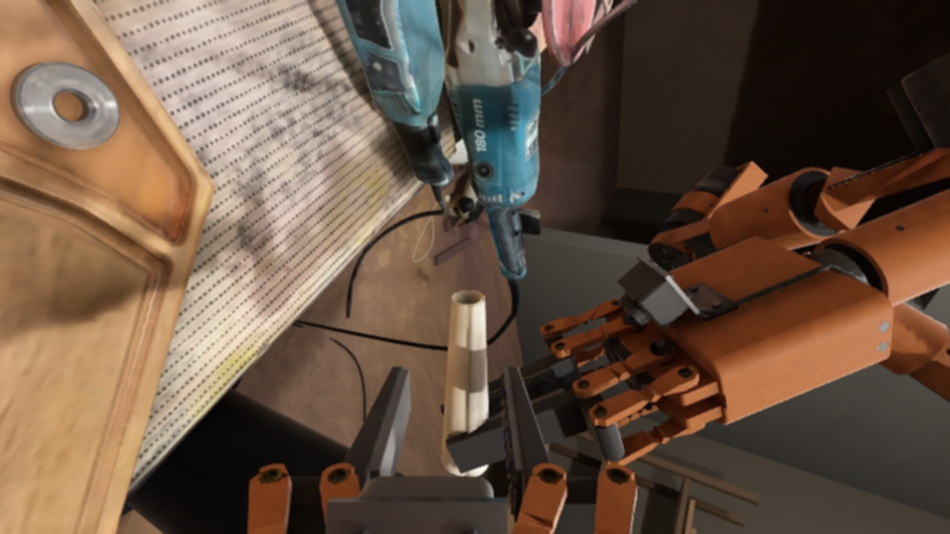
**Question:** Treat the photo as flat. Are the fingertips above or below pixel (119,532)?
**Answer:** above

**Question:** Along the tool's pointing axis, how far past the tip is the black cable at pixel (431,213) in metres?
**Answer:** approx. 0.406 m

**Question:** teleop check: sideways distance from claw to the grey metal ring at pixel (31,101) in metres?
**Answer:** left: 0.198 m

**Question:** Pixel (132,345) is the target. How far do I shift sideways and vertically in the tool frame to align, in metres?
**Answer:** left: 0.197 m; down: 0.012 m

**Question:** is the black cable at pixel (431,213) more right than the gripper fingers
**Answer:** no

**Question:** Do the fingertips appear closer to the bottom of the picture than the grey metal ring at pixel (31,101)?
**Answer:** yes

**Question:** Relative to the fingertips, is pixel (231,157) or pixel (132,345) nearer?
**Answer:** pixel (132,345)

